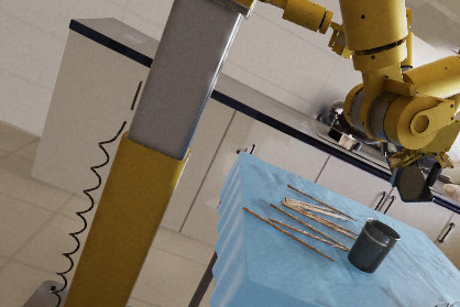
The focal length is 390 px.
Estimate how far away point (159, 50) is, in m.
0.846
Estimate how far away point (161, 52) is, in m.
0.845
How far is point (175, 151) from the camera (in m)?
0.932
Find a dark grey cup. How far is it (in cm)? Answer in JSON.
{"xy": [373, 243], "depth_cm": 83.1}
